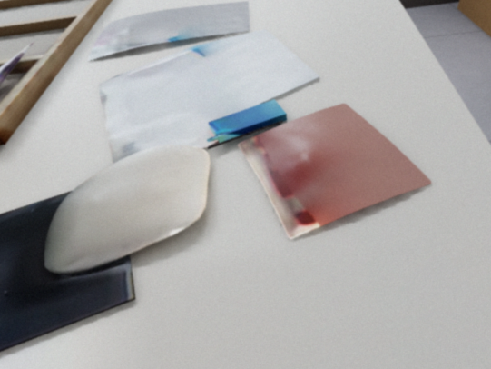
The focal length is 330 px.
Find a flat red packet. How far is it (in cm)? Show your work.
Position in the image: (340, 165)
Opposite edges: (265, 190), (390, 140)
Apparent span = sqrt((390 - 265)^2 + (190 - 140)^2) = 135 px
Actual span ≈ 10.3 cm
Depth = focal length * actual span / apparent span = 330 * 10.3 / 135 = 25.2 cm
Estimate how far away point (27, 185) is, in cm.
27.4
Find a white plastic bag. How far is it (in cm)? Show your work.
Position in the image: (147, 95)
Opposite edges: (107, 132), (299, 58)
Apparent span = sqrt((299 - 107)^2 + (132 - 58)^2) = 206 px
Actual span ≈ 21.0 cm
Depth = focal length * actual span / apparent span = 330 * 21.0 / 206 = 33.6 cm
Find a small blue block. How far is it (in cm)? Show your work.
Position in the image: (264, 111)
Opposite edges: (213, 133), (282, 109)
Apparent span = sqrt((282 - 213)^2 + (133 - 109)^2) = 73 px
Actual span ≈ 6.5 cm
Depth = focal length * actual span / apparent span = 330 * 6.5 / 73 = 29.4 cm
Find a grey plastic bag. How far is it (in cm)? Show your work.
Position in the image: (204, 22)
Opposite edges: (95, 41), (248, 12)
Apparent span = sqrt((248 - 95)^2 + (41 - 12)^2) = 156 px
Actual span ≈ 21.6 cm
Depth = focal length * actual span / apparent span = 330 * 21.6 / 156 = 45.7 cm
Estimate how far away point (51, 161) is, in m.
0.293
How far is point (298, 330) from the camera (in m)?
0.171
